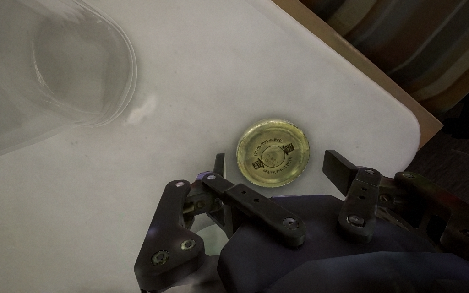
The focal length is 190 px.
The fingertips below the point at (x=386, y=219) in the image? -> no
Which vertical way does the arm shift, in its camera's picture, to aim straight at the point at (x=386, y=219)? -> down
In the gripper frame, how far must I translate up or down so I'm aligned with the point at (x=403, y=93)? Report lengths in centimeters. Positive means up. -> +5.1
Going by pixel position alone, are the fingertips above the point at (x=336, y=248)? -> yes
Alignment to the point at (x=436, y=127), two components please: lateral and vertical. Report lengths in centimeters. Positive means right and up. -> (+19.3, +1.5)
